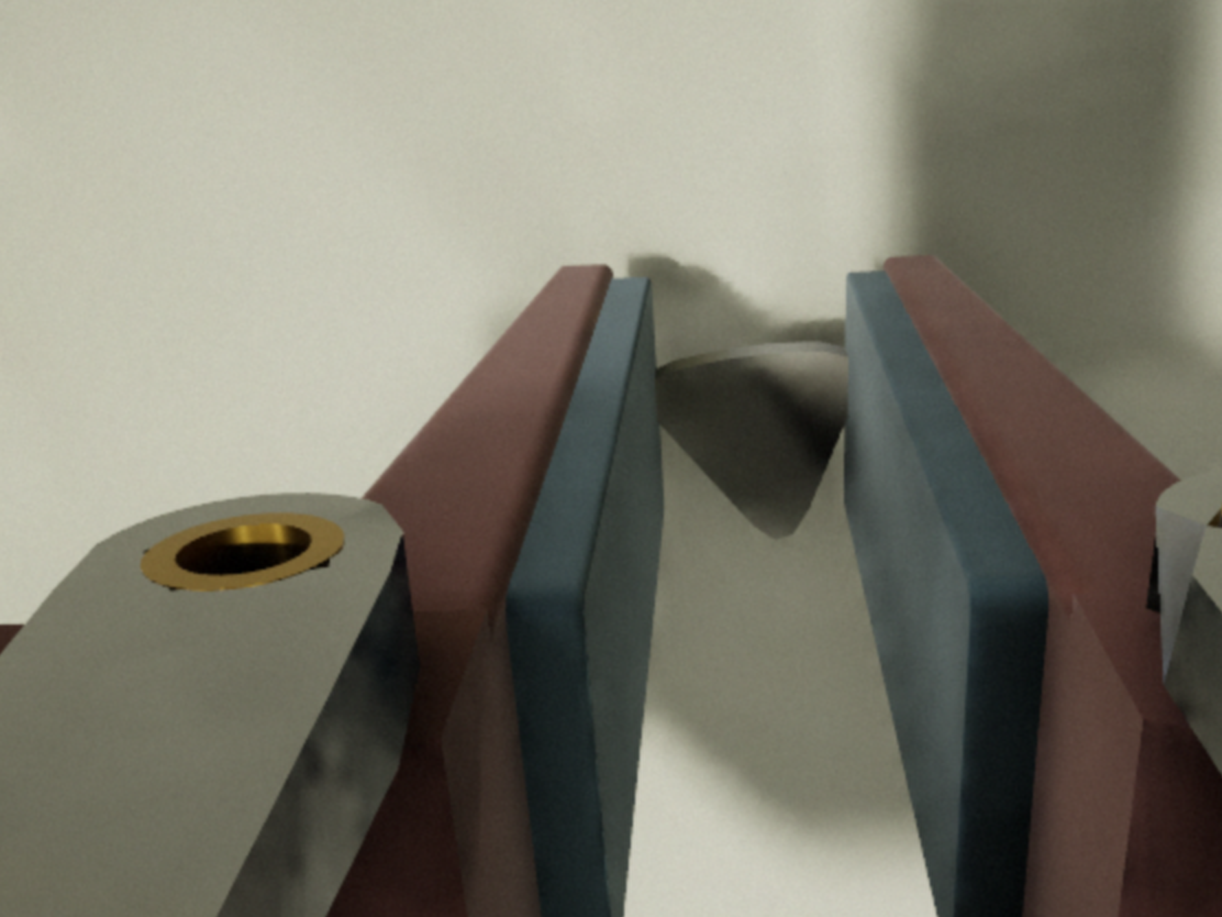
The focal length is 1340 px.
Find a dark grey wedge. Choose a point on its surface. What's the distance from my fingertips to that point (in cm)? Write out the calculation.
Where the fingertips would meet: pixel (752, 402), depth: about 10.7 cm
Dark grey wedge: pixel (757, 421), depth: about 10.6 cm
Ahead = object depth - fingertip depth = 10.6 - 10.7 = -0.1 cm
Right of the fingertips: about 0.0 cm
Down from the fingertips: about 0.2 cm
Straight-line distance = sqrt(ahead^2 + right^2 + down^2) = sqrt((-0.1)^2 + 0.0^2 + 0.2^2) = 0.2 cm
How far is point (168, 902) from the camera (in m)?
0.026
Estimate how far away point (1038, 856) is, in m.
0.055
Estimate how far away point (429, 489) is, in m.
0.060
